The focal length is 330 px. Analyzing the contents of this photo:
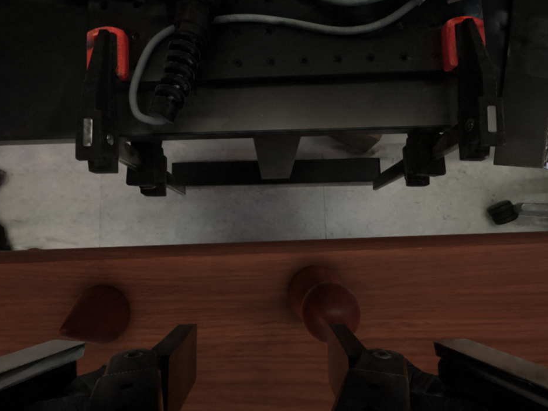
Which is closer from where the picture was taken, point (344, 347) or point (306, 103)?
point (344, 347)

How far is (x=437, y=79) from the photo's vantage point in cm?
26.4

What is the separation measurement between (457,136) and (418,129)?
28mm

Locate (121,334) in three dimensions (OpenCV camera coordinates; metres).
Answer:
(-0.104, 0.088, 0.229)

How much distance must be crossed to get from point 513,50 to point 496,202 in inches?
33.80

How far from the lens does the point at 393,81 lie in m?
0.264

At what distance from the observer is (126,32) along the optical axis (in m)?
0.253

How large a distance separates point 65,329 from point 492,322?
273 mm

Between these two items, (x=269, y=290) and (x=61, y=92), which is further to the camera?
(x=61, y=92)

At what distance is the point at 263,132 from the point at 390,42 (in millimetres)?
118

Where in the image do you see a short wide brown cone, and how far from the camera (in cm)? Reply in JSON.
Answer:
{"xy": [93, 320], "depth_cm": 20.4}

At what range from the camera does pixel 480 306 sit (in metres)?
0.235

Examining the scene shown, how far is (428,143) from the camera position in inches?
11.59

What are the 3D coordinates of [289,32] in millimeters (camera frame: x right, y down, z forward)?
(12, -133, 254)

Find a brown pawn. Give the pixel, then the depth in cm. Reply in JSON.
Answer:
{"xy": [312, 283], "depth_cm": 20.8}

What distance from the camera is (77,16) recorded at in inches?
10.48

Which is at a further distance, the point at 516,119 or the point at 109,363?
the point at 516,119

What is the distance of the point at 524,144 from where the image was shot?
0.250 m

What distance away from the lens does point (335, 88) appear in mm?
263
